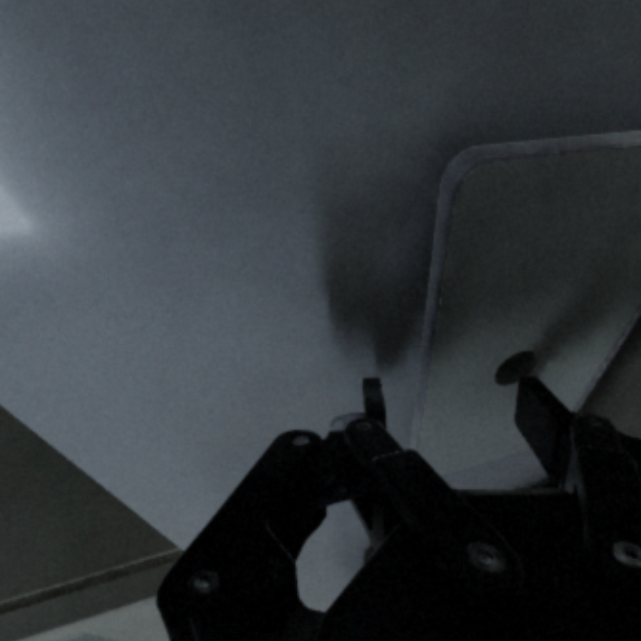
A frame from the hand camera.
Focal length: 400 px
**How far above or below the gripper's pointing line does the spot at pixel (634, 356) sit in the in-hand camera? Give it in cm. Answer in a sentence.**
Seen from the wrist camera, the spot at pixel (634, 356) sits off the gripper axis vertically, at 1.4 cm up.

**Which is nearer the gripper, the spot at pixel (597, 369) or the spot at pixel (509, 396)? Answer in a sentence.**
Checking the spot at pixel (509, 396) against the spot at pixel (597, 369), the one nearer my gripper is the spot at pixel (509, 396).

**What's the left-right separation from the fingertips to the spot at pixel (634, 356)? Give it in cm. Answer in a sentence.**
To be in line with the spot at pixel (634, 356), the fingertips should slide 8.6 cm to the right.

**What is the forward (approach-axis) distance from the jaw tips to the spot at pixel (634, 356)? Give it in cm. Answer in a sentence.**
The gripper's remaining advance to be level with the spot at pixel (634, 356) is 1.3 cm.

